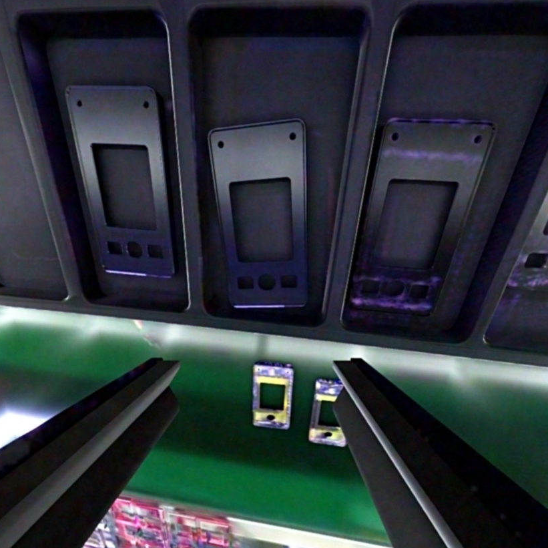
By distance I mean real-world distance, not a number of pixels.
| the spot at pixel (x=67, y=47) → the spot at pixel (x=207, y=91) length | 3.1 in |
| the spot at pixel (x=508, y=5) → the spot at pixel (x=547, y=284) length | 5.1 in |
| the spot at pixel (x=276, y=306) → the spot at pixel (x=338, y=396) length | 2.5 in |
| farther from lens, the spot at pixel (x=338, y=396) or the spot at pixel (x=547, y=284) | the spot at pixel (x=547, y=284) |
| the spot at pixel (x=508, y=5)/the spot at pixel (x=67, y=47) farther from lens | the spot at pixel (x=67, y=47) |
